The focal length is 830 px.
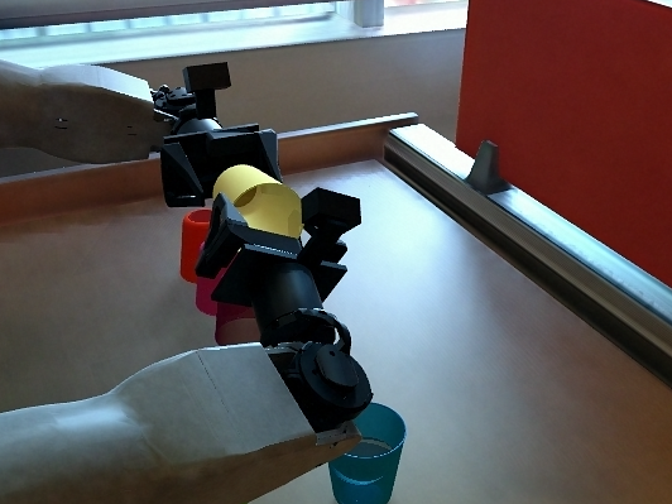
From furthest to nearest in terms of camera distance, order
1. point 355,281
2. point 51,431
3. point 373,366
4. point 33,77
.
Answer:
1. point 355,281
2. point 373,366
3. point 33,77
4. point 51,431

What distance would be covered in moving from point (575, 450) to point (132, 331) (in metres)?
0.542

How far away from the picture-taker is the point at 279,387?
0.590 meters

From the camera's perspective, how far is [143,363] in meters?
0.977

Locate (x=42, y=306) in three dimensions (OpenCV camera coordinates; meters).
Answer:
(-0.379, 0.070, 1.083)

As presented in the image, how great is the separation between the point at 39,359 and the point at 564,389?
608 mm

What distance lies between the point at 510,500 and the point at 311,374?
11.56 inches

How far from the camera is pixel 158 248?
4.004 feet

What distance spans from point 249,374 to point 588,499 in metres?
0.396

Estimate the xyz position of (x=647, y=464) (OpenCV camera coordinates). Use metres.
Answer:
(0.314, 0.214, 0.831)

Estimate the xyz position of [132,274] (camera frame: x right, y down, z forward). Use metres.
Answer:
(-0.281, 0.031, 1.154)

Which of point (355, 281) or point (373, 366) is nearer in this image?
point (373, 366)

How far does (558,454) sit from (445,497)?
137 mm

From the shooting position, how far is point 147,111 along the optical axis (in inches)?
36.69

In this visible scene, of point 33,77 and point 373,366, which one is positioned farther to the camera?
point 373,366

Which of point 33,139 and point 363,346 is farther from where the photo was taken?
point 363,346

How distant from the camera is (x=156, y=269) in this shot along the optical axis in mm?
1166

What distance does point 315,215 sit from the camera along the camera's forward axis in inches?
25.84

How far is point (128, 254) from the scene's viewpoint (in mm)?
1204

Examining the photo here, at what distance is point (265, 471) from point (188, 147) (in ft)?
1.380

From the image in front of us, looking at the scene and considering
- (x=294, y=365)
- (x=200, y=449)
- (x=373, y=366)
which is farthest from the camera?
(x=373, y=366)

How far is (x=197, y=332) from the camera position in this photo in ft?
3.385

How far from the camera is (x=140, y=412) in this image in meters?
0.524
